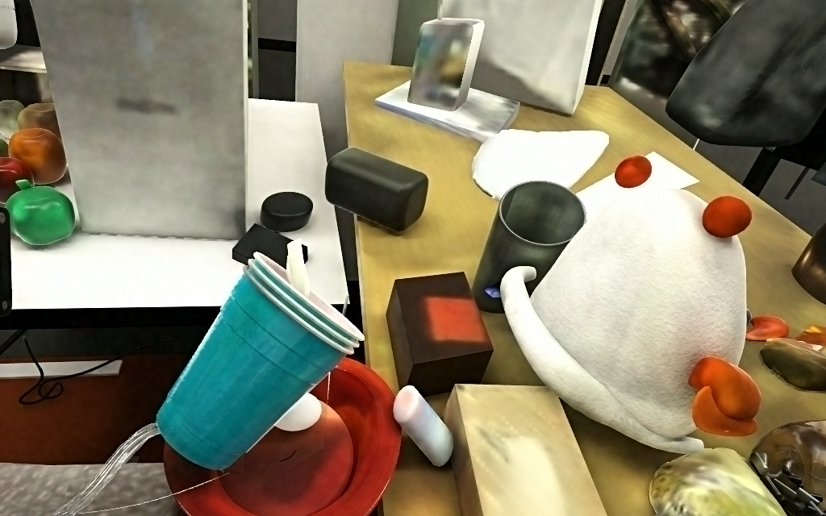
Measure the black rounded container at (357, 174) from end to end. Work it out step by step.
Physical span ~ 13.8 cm
Edges: (325, 169), (424, 207)
Apparent span = sqrt((424 - 325)**2 + (207 - 169)**2) = 106 px
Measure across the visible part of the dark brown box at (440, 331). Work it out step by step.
Physical span ~ 9.3 cm
Edges: (390, 341), (484, 324)
Apparent span = sqrt((484 - 390)**2 + (341 - 324)**2) = 96 px
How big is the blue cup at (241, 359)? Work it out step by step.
Physical span ~ 13.9 cm
Edges: (161, 433), (315, 292)
Apparent span = sqrt((315 - 161)**2 + (433 - 292)**2) = 209 px
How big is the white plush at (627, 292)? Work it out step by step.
Physical span ~ 19.6 cm
Edges: (623, 194), (635, 440)
Apparent span = sqrt((635 - 623)**2 + (440 - 194)**2) = 246 px
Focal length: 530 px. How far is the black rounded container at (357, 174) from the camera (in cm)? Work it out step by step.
Distance from the camera = focal length * physical span / apparent span = 530 * 13.8 / 106 = 69.0 cm
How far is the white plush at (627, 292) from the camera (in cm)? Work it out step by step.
Distance from the camera = focal length * physical span / apparent span = 530 * 19.6 / 246 = 42.2 cm
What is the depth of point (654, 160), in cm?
105.8
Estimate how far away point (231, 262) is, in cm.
76.5
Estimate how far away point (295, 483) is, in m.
0.381
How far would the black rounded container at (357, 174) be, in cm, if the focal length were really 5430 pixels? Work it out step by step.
Distance from the camera = focal length * physical span / apparent span = 5430 * 13.8 / 106 = 706.9 cm
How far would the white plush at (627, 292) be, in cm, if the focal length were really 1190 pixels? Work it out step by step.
Distance from the camera = focal length * physical span / apparent span = 1190 * 19.6 / 246 = 94.8 cm
